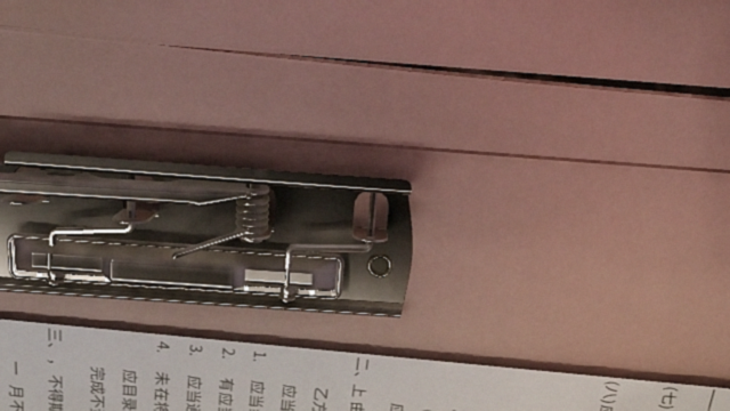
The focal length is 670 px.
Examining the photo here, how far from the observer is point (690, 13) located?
0.13m

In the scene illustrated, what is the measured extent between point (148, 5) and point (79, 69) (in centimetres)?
1.9

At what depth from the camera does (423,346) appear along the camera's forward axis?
151 millimetres

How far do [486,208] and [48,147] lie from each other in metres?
0.09

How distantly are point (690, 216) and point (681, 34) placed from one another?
0.126 feet

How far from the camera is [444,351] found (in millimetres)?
152

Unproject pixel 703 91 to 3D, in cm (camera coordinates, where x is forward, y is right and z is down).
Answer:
(13.8, 7.0, -2.3)

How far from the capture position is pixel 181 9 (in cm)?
13.0

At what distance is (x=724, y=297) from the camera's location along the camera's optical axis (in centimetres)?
14.9

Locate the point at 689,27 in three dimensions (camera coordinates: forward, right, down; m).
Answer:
(0.132, 0.064, -0.035)

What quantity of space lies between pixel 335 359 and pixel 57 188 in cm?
6.7

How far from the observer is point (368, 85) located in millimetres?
134

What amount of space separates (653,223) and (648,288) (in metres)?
0.01

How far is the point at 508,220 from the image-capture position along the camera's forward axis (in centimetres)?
14.3

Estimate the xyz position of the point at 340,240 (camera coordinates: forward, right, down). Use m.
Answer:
(0.143, -0.005, 0.007)

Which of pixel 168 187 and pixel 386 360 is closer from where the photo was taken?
pixel 168 187

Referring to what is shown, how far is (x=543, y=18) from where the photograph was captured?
131mm

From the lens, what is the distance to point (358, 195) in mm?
141

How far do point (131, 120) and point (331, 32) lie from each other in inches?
1.74
